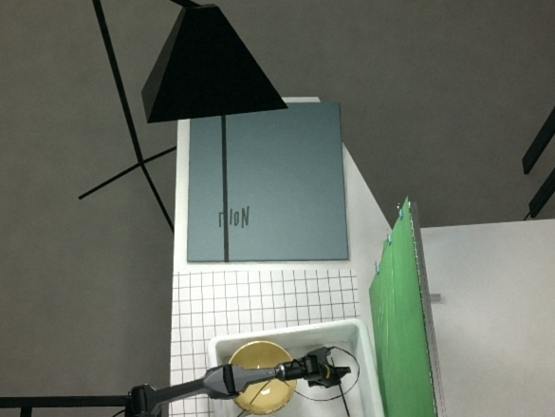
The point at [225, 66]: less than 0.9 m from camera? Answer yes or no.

no

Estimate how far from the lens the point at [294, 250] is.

2.96 m

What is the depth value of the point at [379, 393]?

2.63 m

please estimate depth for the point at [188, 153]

3.12 m

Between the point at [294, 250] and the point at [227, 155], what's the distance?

0.44 m

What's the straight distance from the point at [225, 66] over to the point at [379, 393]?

1.14 m

